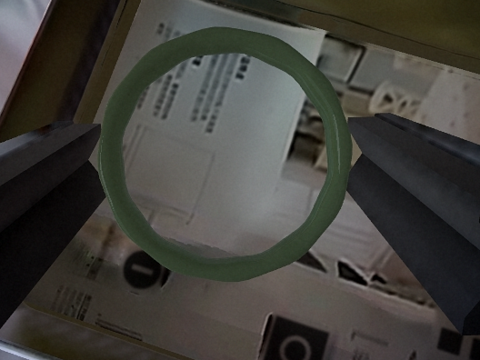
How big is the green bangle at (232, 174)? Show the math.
True size: about 6.7 cm
Edge pixels: (180, 36), (269, 272)
Size in pixels = sqrt((269 - 180)^2 + (272 - 36)^2) = 252 px
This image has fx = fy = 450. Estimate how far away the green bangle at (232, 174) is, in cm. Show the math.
Depth = focal length * true size / size in pixels = 450 * 6.7 / 252 = 12.0 cm
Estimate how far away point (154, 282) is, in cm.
16.7
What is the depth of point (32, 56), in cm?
13.6
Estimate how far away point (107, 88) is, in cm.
18.1
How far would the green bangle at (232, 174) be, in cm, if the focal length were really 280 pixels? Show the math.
Depth = focal length * true size / size in pixels = 280 * 6.7 / 252 = 7.4 cm
